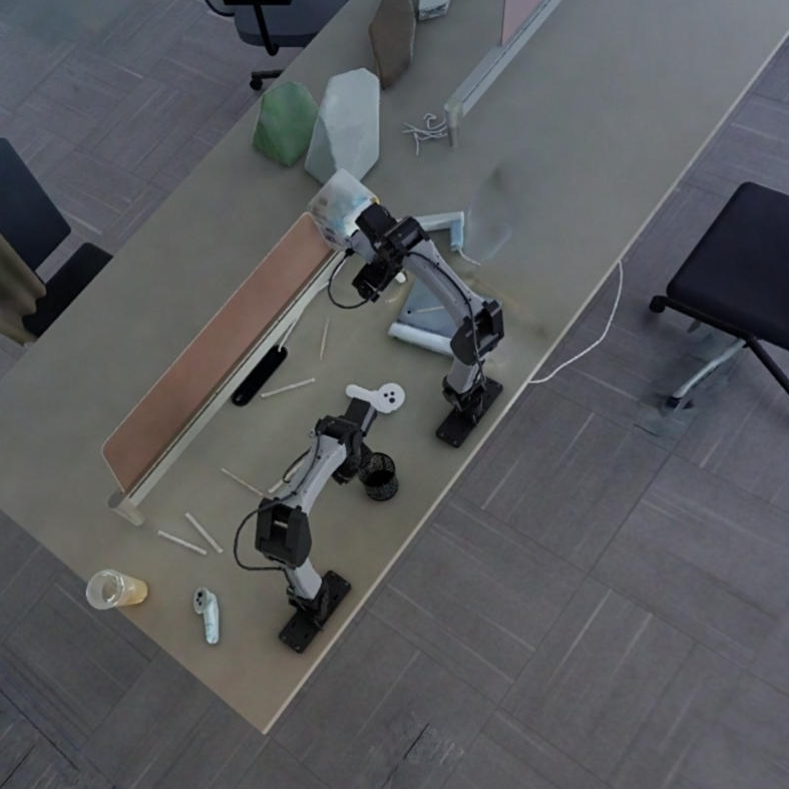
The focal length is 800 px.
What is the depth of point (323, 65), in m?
2.574
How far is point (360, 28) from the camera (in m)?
2.604
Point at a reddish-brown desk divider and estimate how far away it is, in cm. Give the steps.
Position in the image: (147, 451)
Edge pixels: (108, 502), (318, 226)
Apparent size = sqrt((318 - 108)^2 + (502 - 226)^2) = 347 px
True size ≈ 85.8 cm
Distance from the camera = focal length * true size / apparent size = 800 * 85.8 / 347 = 197.8 cm
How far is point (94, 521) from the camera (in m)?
2.087
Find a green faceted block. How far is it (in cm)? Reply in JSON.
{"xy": [286, 115], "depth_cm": 236.3}
